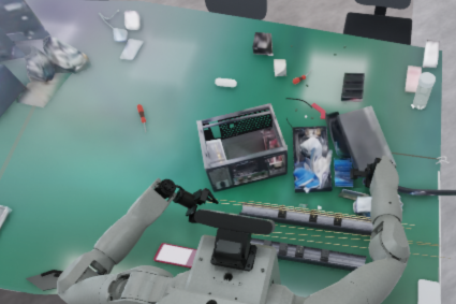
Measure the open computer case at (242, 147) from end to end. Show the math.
Real size: about 35.5 cm
Opposite edges: (202, 157), (283, 137)
Size in pixels = sqrt((283 - 202)^2 + (157 - 137)^2) = 83 px
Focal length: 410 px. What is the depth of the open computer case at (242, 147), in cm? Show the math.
Depth = focal length * real size / size in pixels = 410 * 35.5 / 83 = 175.4 cm
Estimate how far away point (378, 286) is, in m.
1.083
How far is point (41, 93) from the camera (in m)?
2.160
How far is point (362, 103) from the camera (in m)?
2.070
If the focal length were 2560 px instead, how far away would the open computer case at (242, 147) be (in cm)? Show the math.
Depth = focal length * real size / size in pixels = 2560 * 35.5 / 83 = 1094.9 cm
